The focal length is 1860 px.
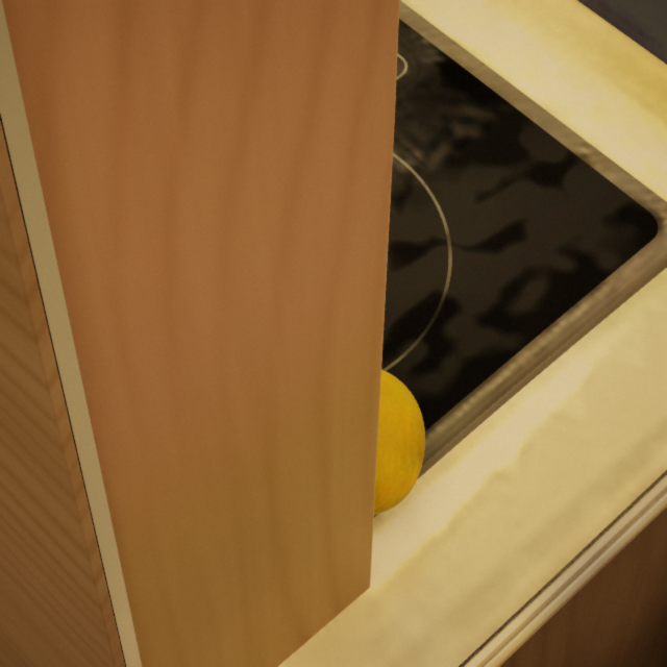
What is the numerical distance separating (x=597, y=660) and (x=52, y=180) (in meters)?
0.479

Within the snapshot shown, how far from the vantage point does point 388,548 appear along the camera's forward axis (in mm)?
519

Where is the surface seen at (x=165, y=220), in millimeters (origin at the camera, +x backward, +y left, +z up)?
(-321, 29, 19)

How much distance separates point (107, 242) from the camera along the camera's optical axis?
31.5 cm

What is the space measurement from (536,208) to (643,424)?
80mm

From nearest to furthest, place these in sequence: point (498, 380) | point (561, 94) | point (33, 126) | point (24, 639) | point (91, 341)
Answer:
1. point (33, 126)
2. point (91, 341)
3. point (24, 639)
4. point (498, 380)
5. point (561, 94)

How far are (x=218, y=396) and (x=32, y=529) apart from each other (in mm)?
58

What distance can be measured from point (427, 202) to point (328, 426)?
0.580ft

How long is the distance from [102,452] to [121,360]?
0.026 m

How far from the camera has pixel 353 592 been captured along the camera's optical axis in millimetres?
505

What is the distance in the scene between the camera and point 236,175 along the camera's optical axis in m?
0.326

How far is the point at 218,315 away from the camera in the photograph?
0.353m

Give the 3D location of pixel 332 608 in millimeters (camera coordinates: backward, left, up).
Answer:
(-501, 0, -74)

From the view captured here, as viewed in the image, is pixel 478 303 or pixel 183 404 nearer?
pixel 183 404

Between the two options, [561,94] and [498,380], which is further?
[561,94]

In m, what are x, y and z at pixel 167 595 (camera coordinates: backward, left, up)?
(-0.420, 0.037, -0.059)

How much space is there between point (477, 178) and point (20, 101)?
331 millimetres

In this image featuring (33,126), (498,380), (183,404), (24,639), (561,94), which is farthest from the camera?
(561,94)

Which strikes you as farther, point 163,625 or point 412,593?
point 412,593

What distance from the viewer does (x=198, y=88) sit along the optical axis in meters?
0.301

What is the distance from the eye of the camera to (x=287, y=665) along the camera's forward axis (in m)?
0.500

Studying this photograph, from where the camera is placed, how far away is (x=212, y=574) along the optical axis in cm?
42.7

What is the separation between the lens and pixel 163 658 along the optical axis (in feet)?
1.445
